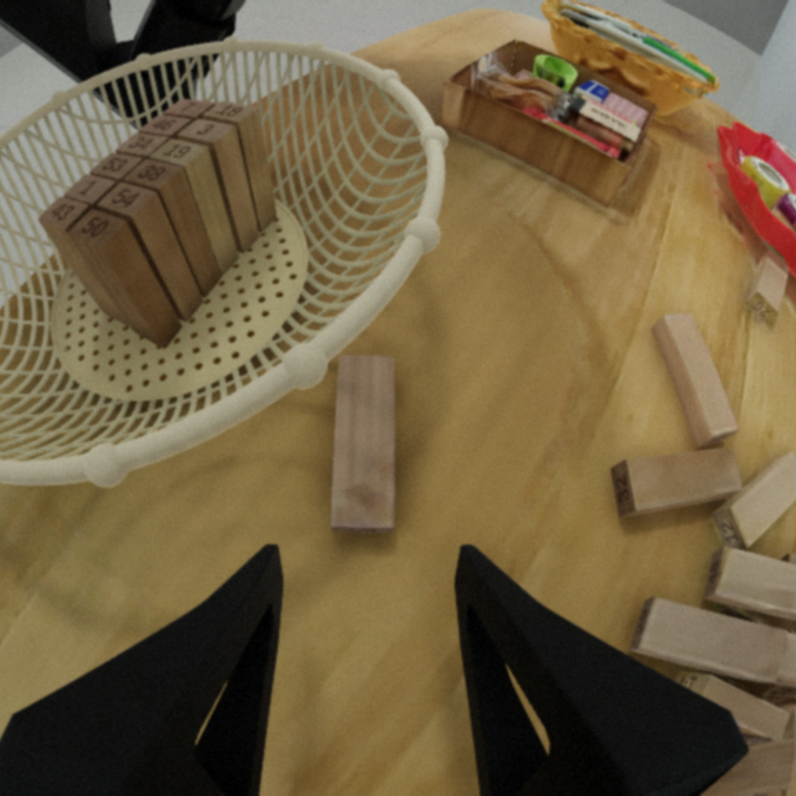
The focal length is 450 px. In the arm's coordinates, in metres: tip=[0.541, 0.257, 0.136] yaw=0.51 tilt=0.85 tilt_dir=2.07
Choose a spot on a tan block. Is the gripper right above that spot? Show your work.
Tan block: at (368, 474)
Going straight down, the gripper lands at: (365, 574)
Error right in the picture ≈ 0.000 m
Error up in the picture ≈ 0.033 m
Picture right, in the arm's axes = (cos(yaw), sin(yaw)) = (cos(0.51), sin(0.51)) = (0.873, 0.488)
Picture up, in the arm's axes = (-sin(yaw), cos(yaw)) = (-0.488, 0.873)
Move = error right * picture right + error up * picture up = 0.000 * (0.873, 0.488) + 0.033 * (-0.488, 0.873) = (-0.016, 0.029) m
Goal = tip + move = (0.541, 0.257) + (-0.016, 0.029) = (0.525, 0.286) m
Length of the move = sqrt((-0.016)^2 + 0.029^2) = 0.033 m
Lined up (within 0.02 m)? 0.033 >= 0.02, so no
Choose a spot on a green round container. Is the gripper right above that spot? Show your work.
Green round container: at (549, 64)
Going straight down, the gripper lands at: (365, 574)
Error right in the picture ≈ 0.149 m
Error up in the picture ≈ 0.361 m
Picture right, in the arm's axes = (cos(yaw), sin(yaw)) = (cos(0.51), sin(0.51)) = (0.873, 0.488)
Picture up, in the arm's axes = (-sin(yaw), cos(yaw)) = (-0.488, 0.873)
Move = error right * picture right + error up * picture up = 0.149 * (0.873, 0.488) + 0.361 * (-0.488, 0.873) = (-0.046, 0.388) m
Goal = tip + move = (0.541, 0.257) + (-0.046, 0.388) = (0.495, 0.645) m
Length of the move = sqrt((-0.046)^2 + 0.388^2) = 0.391 m
Lined up (within 0.02 m)? 0.391 >= 0.02, so no
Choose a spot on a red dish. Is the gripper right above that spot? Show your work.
Red dish: at (792, 252)
Going straight down, the gripper lands at: (365, 574)
Error right in the picture ≈ 0.300 m
Error up in the picture ≈ 0.175 m
Picture right, in the arm's axes = (cos(yaw), sin(yaw)) = (cos(0.51), sin(0.51)) = (0.873, 0.488)
Picture up, in the arm's axes = (-sin(yaw), cos(yaw)) = (-0.488, 0.873)
Move = error right * picture right + error up * picture up = 0.300 * (0.873, 0.488) + 0.175 * (-0.488, 0.873) = (0.176, 0.299) m
Goal = tip + move = (0.541, 0.257) + (0.176, 0.299) = (0.717, 0.556) m
Length of the move = sqrt(0.176^2 + 0.299^2) = 0.347 m
Lined up (within 0.02 m)? 0.347 >= 0.02, so no
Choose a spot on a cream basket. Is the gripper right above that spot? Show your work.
Cream basket: at (192, 364)
Going straight down, the gripper lands at: (365, 574)
Error right in the picture ≈ -0.074 m
Error up in the picture ≈ 0.081 m
Picture right, in the arm's axes = (cos(yaw), sin(yaw)) = (cos(0.51), sin(0.51)) = (0.873, 0.488)
Picture up, in the arm's axes = (-sin(yaw), cos(yaw)) = (-0.488, 0.873)
Move = error right * picture right + error up * picture up = -0.074 * (0.873, 0.488) + 0.081 * (-0.488, 0.873) = (-0.104, 0.035) m
Goal = tip + move = (0.541, 0.257) + (-0.104, 0.035) = (0.437, 0.292) m
Length of the move = sqrt((-0.104)^2 + 0.035^2) = 0.110 m
Lined up (within 0.02 m)? 0.110 >= 0.02, so no
